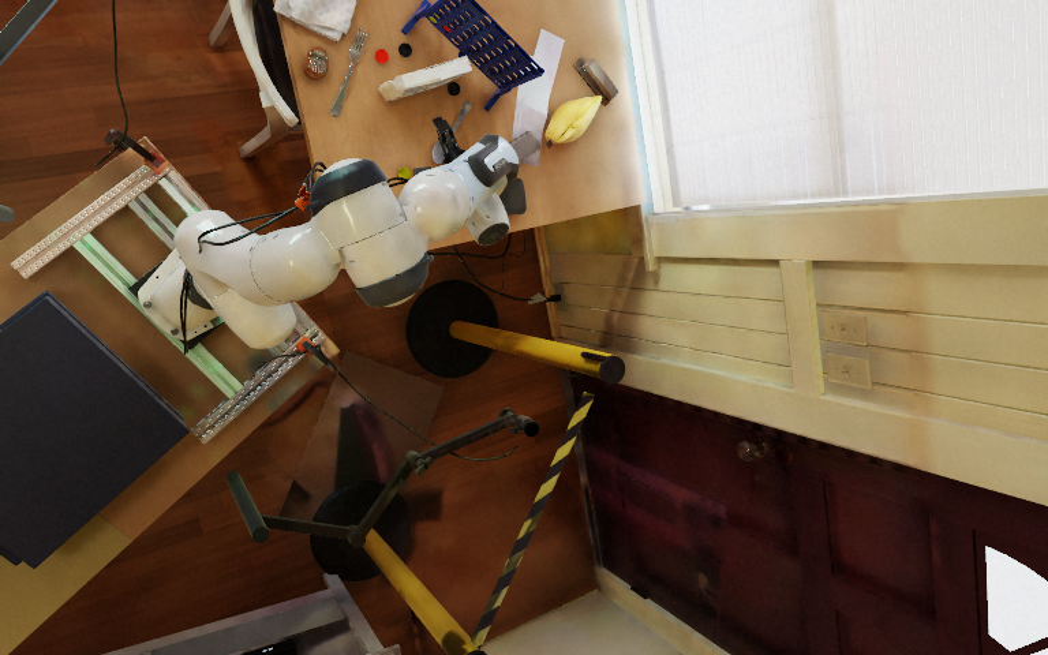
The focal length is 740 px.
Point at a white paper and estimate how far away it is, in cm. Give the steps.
Location: (547, 45)
Opposite edges: (530, 130), (551, 34)
Size in pixels = √((551 − 530)² + (130 − 34)²) = 98 px
Actual size ≈ 25.6 cm
Depth = focal length × actual size ÷ size in pixels = 740 × 25.6 ÷ 98 = 193.3 cm
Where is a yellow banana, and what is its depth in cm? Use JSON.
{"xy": [564, 126], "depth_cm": 188.2}
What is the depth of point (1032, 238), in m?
1.245
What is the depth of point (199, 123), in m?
2.220
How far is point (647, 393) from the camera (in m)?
2.428
